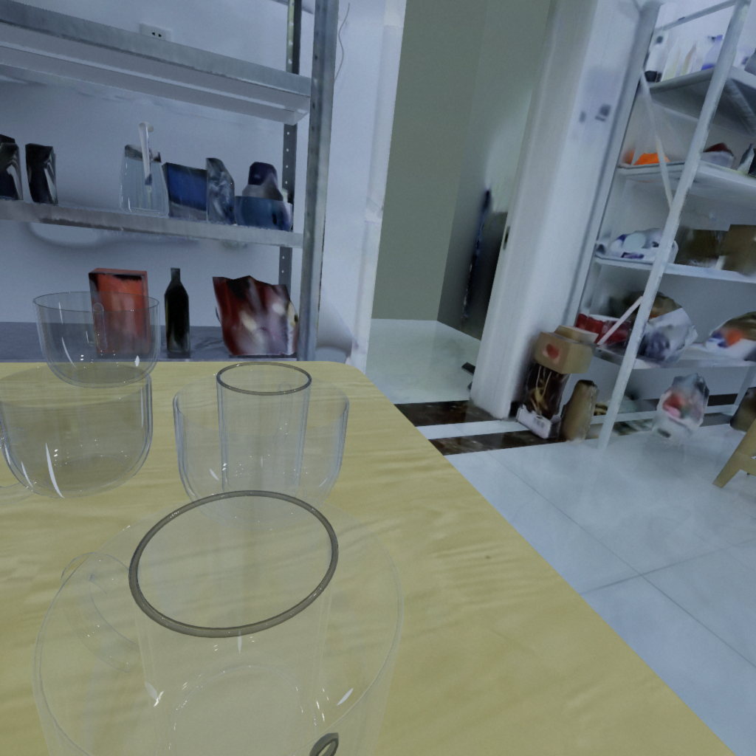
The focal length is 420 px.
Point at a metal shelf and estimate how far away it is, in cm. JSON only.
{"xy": [172, 76], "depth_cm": 107.3}
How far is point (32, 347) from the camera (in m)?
1.108
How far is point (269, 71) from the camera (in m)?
1.009
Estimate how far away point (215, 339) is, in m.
1.371
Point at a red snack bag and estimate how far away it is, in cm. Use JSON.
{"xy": [254, 317], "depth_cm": 122.3}
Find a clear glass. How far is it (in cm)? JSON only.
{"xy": [235, 575], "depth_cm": 15.0}
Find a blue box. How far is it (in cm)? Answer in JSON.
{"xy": [183, 201], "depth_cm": 109.7}
